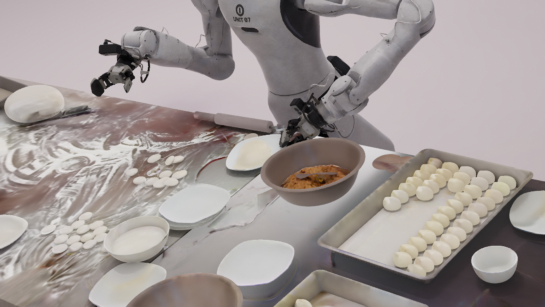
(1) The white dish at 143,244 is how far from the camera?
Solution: Depth: 2.58m.
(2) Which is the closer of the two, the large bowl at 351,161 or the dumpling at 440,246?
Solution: It's the dumpling.
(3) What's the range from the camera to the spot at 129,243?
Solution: Maybe 2.60m.
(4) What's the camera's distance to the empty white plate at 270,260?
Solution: Estimated at 2.44m.
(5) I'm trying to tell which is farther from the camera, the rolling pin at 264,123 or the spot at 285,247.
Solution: That's the rolling pin at 264,123.
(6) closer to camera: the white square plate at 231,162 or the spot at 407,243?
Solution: That would be the spot at 407,243.
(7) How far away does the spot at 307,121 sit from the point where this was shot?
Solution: Roughly 2.81m from the viewpoint.
